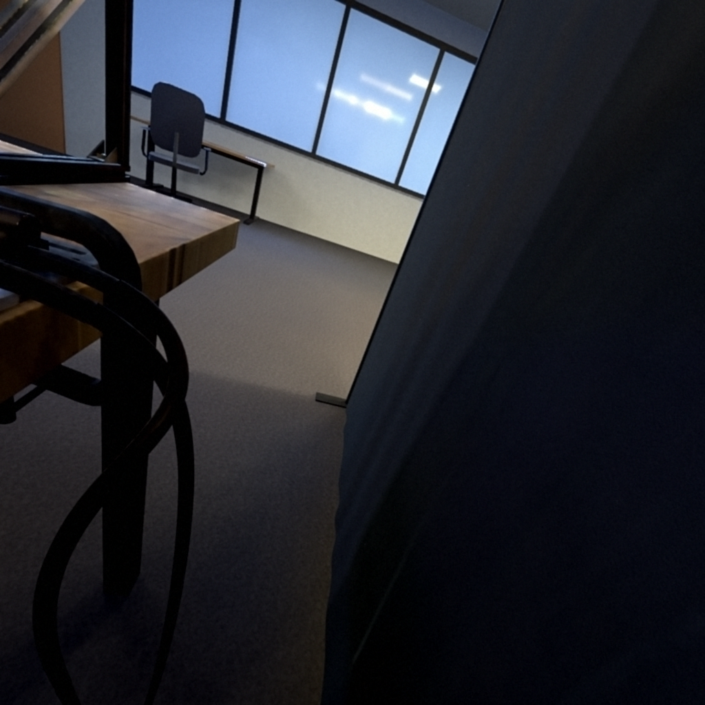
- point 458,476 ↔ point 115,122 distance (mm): 580
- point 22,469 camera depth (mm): 865
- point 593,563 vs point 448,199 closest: point 593,563
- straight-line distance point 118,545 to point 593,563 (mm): 759
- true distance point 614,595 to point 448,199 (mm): 882
